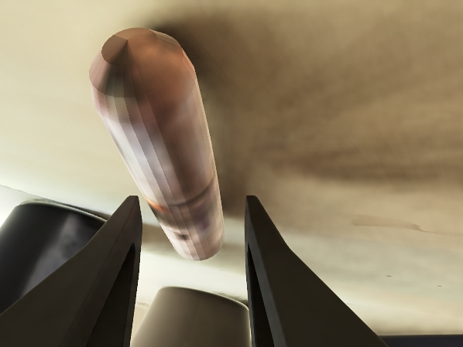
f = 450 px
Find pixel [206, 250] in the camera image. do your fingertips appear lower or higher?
higher
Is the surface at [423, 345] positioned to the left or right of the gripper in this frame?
right
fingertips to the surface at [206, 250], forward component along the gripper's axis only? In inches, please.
0.4
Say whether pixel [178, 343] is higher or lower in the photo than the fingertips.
lower
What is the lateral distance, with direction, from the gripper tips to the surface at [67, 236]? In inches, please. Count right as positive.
-2.7
